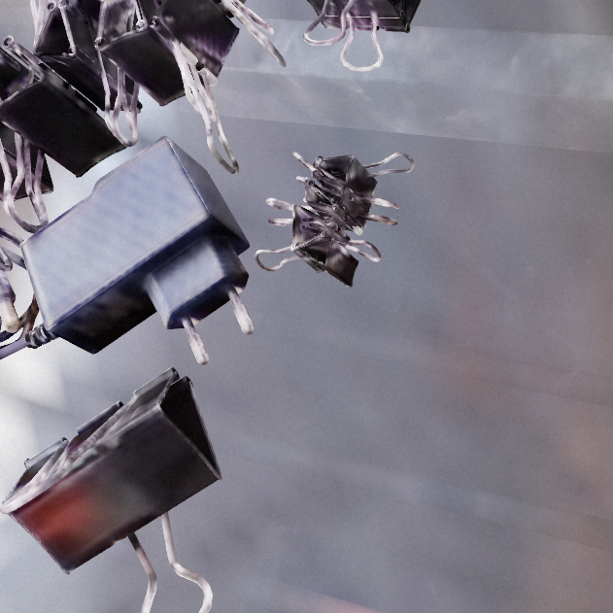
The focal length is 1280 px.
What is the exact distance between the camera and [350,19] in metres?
0.43

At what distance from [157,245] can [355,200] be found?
6.5 centimetres

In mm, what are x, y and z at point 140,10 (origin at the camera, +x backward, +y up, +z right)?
(-432, 100, -56)

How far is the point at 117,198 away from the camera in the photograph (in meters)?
0.42

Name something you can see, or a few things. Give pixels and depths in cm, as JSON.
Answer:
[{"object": "blue-grey power adapter", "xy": [117, 233], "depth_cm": 42.1}, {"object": "grey coiled cord", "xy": [5, 308], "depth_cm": 44.0}, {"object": "large black binder clip", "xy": [159, 422], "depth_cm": 39.3}]

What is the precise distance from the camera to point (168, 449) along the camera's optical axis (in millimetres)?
398

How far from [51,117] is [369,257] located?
0.12 meters

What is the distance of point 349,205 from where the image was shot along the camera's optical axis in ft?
1.32

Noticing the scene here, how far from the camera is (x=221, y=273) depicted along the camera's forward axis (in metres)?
0.41

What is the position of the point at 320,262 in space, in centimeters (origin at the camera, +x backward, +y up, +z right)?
(-39.3, 1.3, 0.4)

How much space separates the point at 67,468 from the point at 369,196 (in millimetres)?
125

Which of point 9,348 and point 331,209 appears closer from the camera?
point 331,209

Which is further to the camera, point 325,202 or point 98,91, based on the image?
point 98,91

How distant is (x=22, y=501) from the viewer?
1.184ft

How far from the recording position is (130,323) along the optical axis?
436mm

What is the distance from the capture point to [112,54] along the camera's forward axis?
17.14 inches

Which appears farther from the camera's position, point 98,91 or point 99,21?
point 98,91

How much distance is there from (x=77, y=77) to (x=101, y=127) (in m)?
0.02
